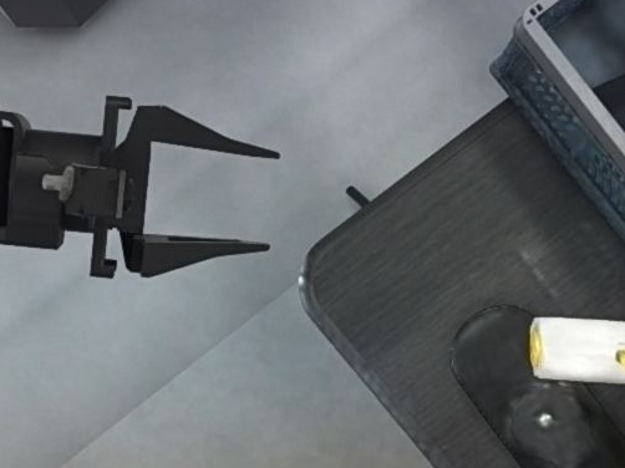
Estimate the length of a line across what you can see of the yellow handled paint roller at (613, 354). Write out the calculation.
Real span ~ 4.0 cm
Edge pixels: (609, 383), (619, 321)
Span in pixels = sqrt((619 - 609)**2 + (383 - 321)**2) = 63 px
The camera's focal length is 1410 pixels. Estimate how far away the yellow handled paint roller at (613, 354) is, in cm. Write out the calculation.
Distance = focal length * real span / span in pixels = 1410 * 4.0 / 63 = 89.5 cm
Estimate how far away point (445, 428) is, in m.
1.146
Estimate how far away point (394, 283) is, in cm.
115.3
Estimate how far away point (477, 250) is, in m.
1.145
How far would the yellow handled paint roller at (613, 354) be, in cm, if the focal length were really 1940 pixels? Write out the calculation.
Distance = focal length * real span / span in pixels = 1940 * 4.0 / 63 = 123.2 cm
